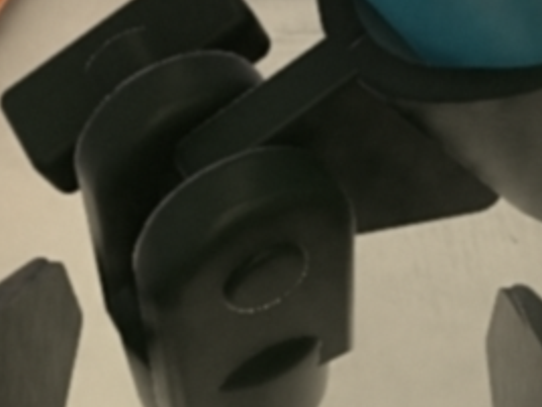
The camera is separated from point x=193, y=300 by 4.4 in.
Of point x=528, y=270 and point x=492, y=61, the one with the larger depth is point x=528, y=270.
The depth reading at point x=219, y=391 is 4.9 in.
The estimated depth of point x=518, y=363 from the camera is 5.2 in.
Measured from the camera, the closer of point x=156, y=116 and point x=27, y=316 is point x=156, y=116.
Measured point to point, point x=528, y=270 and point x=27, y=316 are 13.6 in apart.
